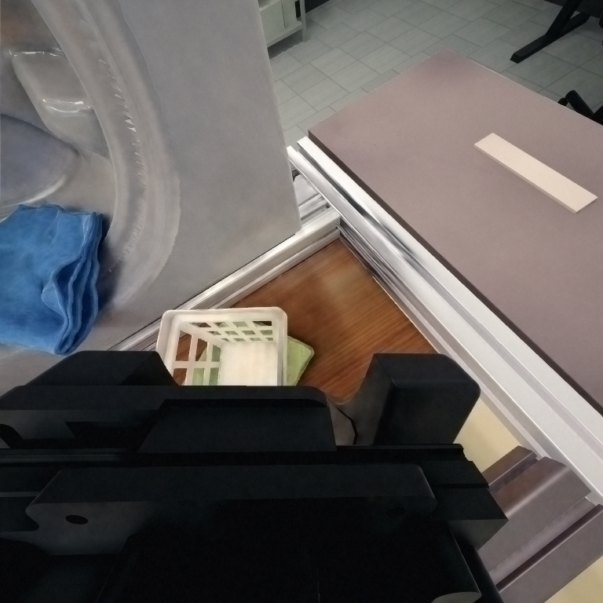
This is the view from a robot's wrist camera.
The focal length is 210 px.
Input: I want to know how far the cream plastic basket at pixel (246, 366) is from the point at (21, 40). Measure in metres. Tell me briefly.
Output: Somewhere around 0.251 m.
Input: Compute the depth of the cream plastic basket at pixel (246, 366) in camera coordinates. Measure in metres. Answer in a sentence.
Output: That's 0.206 m.
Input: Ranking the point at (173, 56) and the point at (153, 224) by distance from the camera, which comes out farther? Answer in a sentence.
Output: The point at (153, 224) is more distant.
